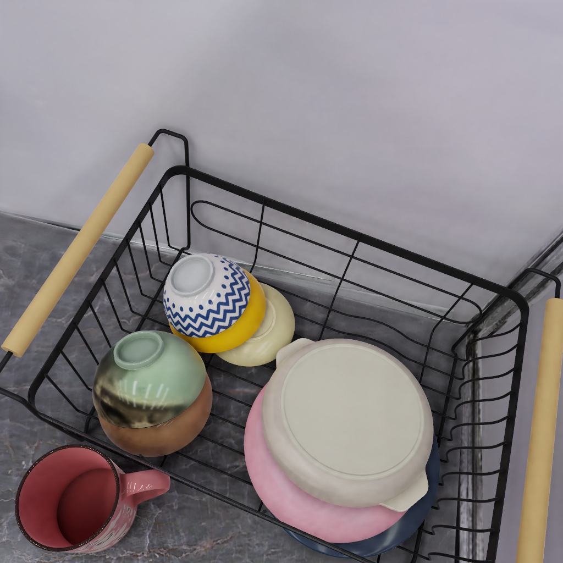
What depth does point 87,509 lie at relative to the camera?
553 mm

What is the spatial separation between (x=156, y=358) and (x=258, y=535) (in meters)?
0.223

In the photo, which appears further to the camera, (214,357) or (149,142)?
(214,357)

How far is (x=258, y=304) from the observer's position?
61.7 centimetres

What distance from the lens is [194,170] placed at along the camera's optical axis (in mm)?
593

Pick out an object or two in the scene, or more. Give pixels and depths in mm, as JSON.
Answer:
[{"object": "black wire basket", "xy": [534, 552], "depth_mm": 392}, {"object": "pink patterned mug", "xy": [82, 505], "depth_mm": 555}, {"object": "cream white bowl", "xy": [370, 415], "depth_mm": 556}, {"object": "green bowl", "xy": [160, 376], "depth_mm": 526}]

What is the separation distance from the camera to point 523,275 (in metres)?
0.534

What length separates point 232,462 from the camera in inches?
23.38

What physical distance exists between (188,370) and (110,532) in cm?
16.5

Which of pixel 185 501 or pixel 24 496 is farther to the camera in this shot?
pixel 185 501

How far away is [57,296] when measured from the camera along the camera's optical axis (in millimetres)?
461

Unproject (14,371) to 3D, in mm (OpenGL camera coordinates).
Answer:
(-319, -107, -620)

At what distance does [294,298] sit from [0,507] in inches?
16.19

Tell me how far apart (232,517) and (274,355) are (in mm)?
184

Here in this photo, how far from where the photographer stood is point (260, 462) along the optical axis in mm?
552

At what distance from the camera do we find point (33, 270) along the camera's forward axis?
2.247 feet

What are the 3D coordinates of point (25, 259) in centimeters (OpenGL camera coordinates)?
(-34.2, 3.0, -69.2)
